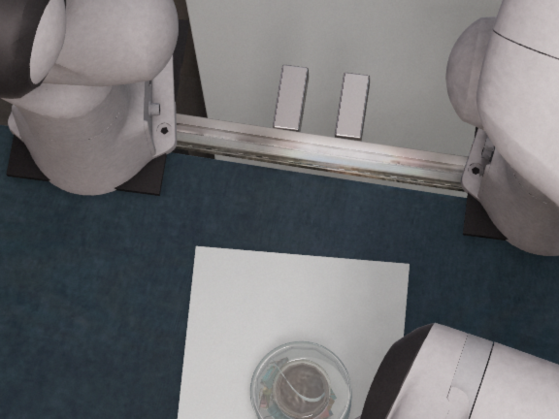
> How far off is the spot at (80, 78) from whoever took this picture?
About 4.8 feet from the camera.
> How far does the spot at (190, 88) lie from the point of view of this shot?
I'd say 8.6 feet.
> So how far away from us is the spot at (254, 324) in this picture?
Roughly 5.8 feet.
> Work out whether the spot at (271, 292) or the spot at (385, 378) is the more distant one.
Looks like the spot at (271, 292).
